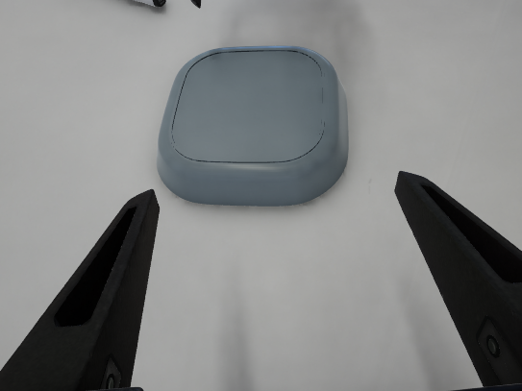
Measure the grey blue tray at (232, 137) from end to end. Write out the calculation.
Physical size ≈ 12.1 cm
Edges: (160, 125), (348, 125)
Size in the image = 348 − 160 = 188 px
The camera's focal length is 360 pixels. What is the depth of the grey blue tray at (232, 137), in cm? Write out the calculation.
Distance from the camera = focal length × physical size / size in the image = 360 × 12.1 / 188 = 23.2 cm
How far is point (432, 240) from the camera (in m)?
0.103
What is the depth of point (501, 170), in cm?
22.3
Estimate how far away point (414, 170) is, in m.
0.228
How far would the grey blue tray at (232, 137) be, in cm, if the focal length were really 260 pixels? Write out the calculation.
Distance from the camera = focal length × physical size / size in the image = 260 × 12.1 / 188 = 16.7 cm
